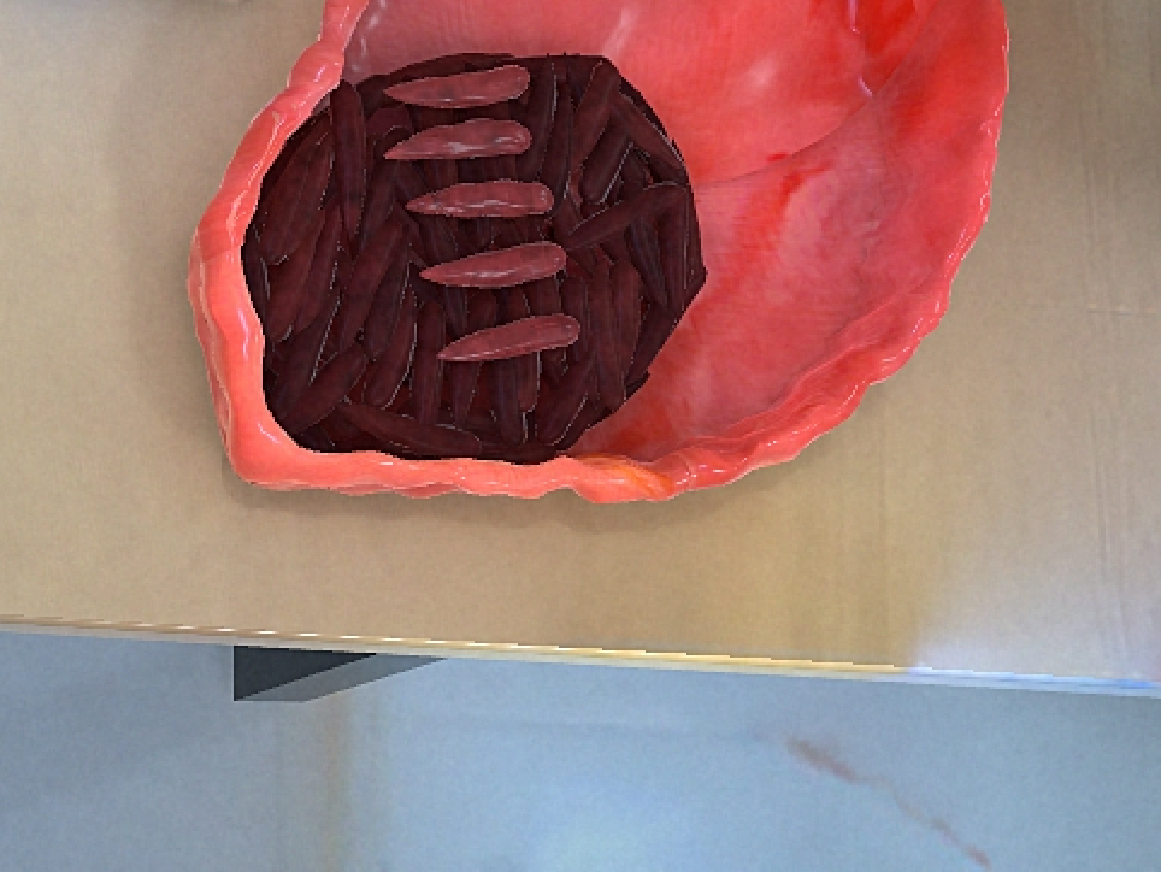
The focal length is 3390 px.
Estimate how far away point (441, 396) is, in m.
1.103
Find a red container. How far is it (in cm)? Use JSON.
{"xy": [810, 90], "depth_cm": 118.5}
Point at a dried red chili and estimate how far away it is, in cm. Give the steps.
Location: (499, 138)
Edge pixels: (400, 143), (529, 133)
Size in pixels = sqrt((529 - 400)**2 + (143 - 133)**2) = 129 px
Real size ~ 4.4 cm
Depth = focal length * real size / size in pixels = 3390 * 4.4 / 129 = 115.6 cm
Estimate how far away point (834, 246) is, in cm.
117.3
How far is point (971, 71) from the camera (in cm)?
115.2
